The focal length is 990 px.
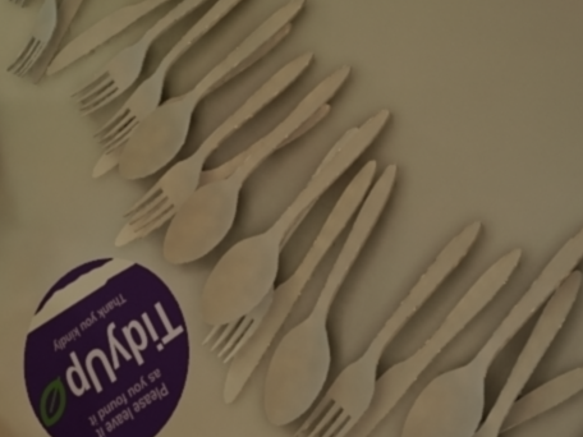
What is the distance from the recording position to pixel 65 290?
0.62 m

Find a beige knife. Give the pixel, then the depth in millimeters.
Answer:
[285, 293], 553 millimeters

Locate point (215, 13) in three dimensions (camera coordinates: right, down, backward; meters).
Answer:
(-0.046, -0.124, -0.594)

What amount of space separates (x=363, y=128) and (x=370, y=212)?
0.05m

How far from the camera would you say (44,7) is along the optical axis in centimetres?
65.5

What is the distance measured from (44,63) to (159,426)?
25.2 centimetres

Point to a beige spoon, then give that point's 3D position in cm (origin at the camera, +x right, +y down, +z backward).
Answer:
(226, 290), at (-3.6, 4.0, -55.3)

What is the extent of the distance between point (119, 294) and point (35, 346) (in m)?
0.07

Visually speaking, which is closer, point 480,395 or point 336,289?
point 480,395

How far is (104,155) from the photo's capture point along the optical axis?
24.36 inches

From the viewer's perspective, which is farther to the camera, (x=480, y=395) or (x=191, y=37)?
(x=191, y=37)

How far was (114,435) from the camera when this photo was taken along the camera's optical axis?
0.58 meters

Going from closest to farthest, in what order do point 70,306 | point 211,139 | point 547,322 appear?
point 547,322 < point 211,139 < point 70,306

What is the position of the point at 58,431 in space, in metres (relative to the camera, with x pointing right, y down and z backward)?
(-0.141, 0.129, -0.601)

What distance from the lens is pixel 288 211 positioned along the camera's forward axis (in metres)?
0.54

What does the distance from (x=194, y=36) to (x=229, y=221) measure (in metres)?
0.12

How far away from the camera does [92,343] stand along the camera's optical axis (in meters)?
0.60

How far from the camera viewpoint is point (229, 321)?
54.1 centimetres

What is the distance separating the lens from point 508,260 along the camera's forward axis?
19.92 inches
